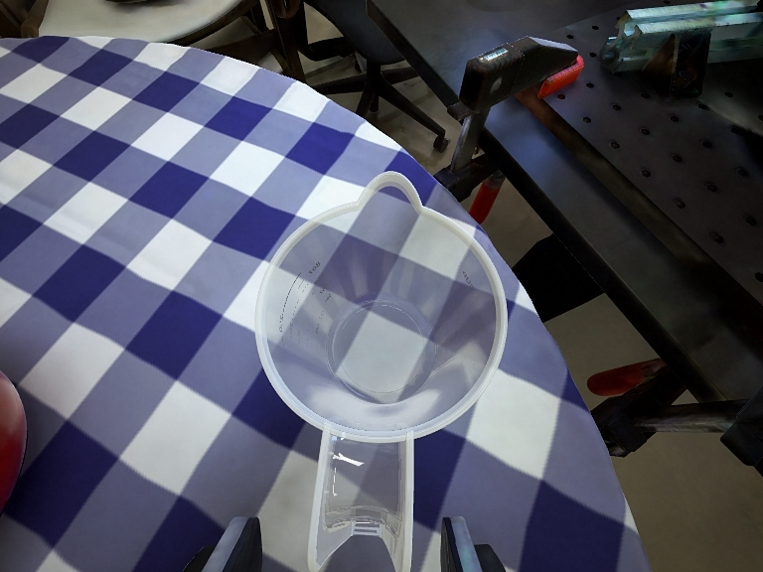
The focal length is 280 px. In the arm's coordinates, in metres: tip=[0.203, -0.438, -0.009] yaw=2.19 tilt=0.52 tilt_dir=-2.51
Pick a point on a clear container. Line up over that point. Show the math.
Clear container: at (411, 319)
Where the gripper would land: (352, 519)
Offset right in the picture: about 0.028 m
Offset up in the picture: about 0.083 m
Picture right, in the arm's axes = (cos(yaw), sin(yaw)) = (cos(2.19), sin(2.19)) = (-0.580, 0.814)
Picture up, in the arm's axes = (-sin(yaw), cos(yaw)) = (-0.814, -0.580)
Move = offset right * picture right + offset up * picture up = 0.028 * (-0.580, 0.814) + 0.083 * (-0.814, -0.580) = (-0.084, -0.025) m
New position = tip + move = (0.203, -0.438) + (-0.084, -0.025) = (0.119, -0.463) m
Distance to move = sqrt((-0.084)^2 + (-0.025)^2) = 0.088 m
Already lined up (within 0.02 m)? 0.088 >= 0.02, so no
